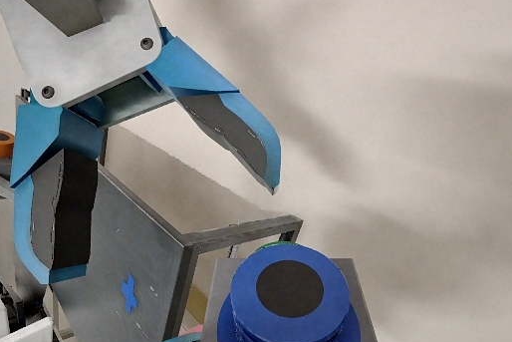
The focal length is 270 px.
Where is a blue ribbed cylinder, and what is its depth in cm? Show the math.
Position in the image: (279, 302)
Endpoints: (230, 290), (342, 328)
Size in pixels = sqrt((342 - 230)^2 + (328 - 290)^2) = 118 px
Real size: about 3.9 cm
Depth = focal length * real size / size in pixels = 270 * 3.9 / 118 = 8.9 cm
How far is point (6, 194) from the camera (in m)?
0.410
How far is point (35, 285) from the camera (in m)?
0.495
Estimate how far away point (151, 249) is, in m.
0.219
